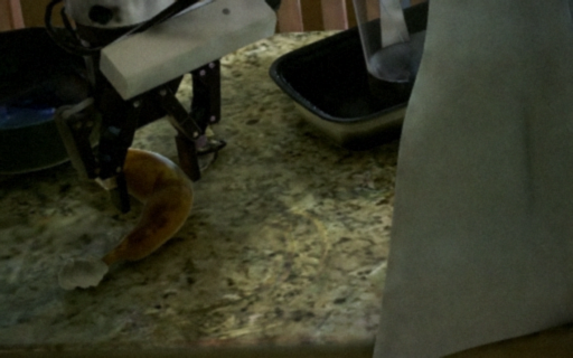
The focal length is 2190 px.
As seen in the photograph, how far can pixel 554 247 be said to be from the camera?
154.8cm

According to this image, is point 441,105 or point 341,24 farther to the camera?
point 341,24

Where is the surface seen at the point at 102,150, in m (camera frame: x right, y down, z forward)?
(-0.146, -0.023, 1.739)

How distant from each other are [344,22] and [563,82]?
2.195 feet

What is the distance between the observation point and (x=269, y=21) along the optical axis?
1646 millimetres

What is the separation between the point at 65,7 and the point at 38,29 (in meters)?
0.29

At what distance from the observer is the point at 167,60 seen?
1605 mm

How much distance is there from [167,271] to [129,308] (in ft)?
0.17

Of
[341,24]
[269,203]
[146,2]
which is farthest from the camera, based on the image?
[341,24]

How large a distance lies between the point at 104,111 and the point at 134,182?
9.3cm

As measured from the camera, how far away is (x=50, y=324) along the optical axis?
166.1 centimetres

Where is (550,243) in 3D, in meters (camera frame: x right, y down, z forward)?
(0.187, 0.046, 1.549)

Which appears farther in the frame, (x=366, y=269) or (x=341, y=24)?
(x=341, y=24)

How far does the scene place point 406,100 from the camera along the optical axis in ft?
6.08

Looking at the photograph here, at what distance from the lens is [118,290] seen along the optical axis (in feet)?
5.54

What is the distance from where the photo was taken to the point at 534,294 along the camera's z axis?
1.55m

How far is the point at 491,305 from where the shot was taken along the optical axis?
1553 millimetres

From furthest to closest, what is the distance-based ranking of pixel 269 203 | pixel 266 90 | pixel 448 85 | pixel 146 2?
pixel 266 90, pixel 269 203, pixel 146 2, pixel 448 85

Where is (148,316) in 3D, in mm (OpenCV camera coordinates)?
(-105, 104, 1653)

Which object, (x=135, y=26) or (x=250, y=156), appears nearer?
(x=135, y=26)

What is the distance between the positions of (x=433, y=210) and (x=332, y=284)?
0.14 meters

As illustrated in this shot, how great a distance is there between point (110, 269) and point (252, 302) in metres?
0.13

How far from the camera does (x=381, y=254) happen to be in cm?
168.1
